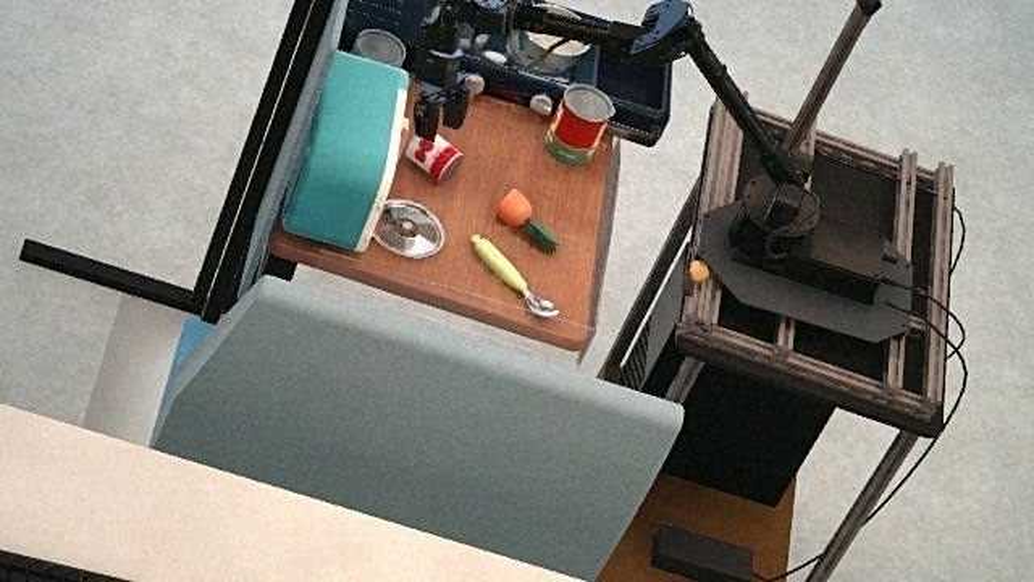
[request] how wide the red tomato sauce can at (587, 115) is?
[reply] Roughly 0.06 m.
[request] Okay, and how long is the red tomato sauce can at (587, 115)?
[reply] Roughly 0.10 m.
